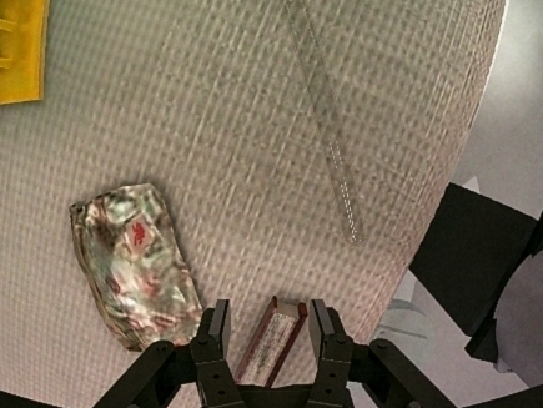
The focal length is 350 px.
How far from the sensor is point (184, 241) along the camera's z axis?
0.28 metres

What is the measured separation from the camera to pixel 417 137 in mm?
259

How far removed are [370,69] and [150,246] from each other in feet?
0.71

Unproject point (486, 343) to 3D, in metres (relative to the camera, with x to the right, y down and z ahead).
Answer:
(0.224, 0.144, 0.297)

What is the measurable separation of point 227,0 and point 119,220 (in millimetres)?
187

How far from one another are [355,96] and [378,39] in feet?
0.17

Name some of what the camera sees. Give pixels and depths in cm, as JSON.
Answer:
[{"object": "clear test tube", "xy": [297, 24], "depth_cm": 21.9}, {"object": "packet", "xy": [145, 256], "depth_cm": 25.7}]

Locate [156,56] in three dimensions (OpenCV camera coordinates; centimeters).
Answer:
(-8.6, -11.2, 24.0)

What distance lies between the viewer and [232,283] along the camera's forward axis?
0.29 m

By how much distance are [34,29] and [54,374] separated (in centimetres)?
36.0

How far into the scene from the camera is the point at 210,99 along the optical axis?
249mm

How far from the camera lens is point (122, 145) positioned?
256 mm

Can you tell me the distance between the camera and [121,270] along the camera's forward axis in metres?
0.25

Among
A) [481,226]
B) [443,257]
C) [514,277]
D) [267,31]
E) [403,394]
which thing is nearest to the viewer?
[403,394]

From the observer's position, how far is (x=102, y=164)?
10.18 inches

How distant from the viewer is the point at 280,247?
0.28m

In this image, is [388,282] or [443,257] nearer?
[388,282]
